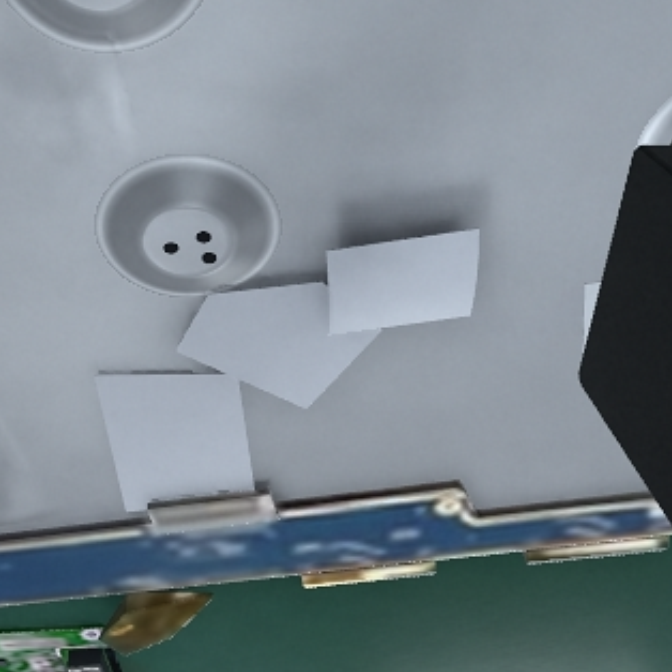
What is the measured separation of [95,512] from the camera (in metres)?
0.269

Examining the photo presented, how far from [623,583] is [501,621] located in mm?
44

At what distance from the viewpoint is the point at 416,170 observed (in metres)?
0.192

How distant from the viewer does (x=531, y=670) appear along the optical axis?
38.5cm

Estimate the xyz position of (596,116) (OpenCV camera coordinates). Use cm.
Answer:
(5.1, -4.4, 18.8)

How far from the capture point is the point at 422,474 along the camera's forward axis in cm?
26.9

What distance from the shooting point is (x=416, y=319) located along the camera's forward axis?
0.714 ft

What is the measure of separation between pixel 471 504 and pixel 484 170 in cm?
11.7

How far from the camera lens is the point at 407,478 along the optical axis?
27.0 centimetres

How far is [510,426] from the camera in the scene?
0.844ft

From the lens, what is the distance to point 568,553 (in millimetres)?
298

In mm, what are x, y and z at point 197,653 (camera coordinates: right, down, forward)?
(-53, 117, 357)

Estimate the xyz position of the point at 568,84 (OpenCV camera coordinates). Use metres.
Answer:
(0.044, -0.049, 0.182)

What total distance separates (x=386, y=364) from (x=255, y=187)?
65 mm

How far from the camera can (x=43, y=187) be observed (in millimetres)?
184
